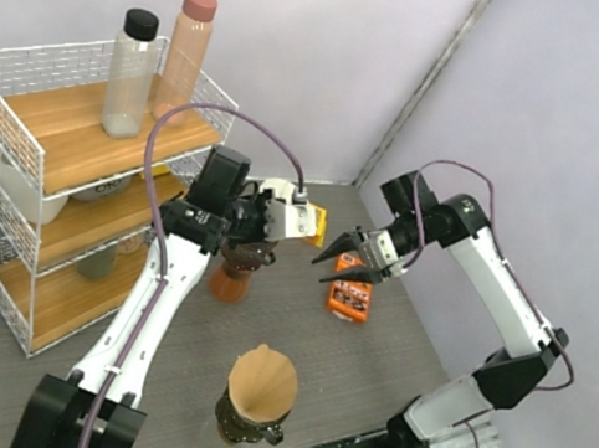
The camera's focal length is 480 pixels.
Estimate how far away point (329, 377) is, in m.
1.027
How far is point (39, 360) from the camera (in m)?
0.825
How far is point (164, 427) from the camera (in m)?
0.831
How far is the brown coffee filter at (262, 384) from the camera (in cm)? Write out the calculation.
Actual size ≈ 10.3 cm
Edge pixels: (246, 353), (280, 416)
Size in pixels = √((280 − 246)² + (416 − 353)²) = 72 px
Distance from the camera = focal length × actual size ÷ size in pixels = 480 × 10.3 ÷ 72 = 68.7 cm
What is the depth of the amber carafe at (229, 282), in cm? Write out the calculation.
Actual size ≈ 8.6 cm
Edge pixels: (211, 274), (247, 290)
Size in pixels = √((247 − 211)² + (290 − 274)²) = 39 px
Distance from the camera = focal length × actual size ÷ size in pixels = 480 × 8.6 ÷ 39 = 105.8 cm
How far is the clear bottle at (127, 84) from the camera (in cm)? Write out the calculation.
Actual size ≈ 5.4 cm
Edge pixels: (108, 81), (149, 89)
Size in pixels = √((149 − 108)² + (89 − 81)²) = 42 px
Distance from the camera = focal length × actual size ÷ size in pixels = 480 × 5.4 ÷ 42 = 61.7 cm
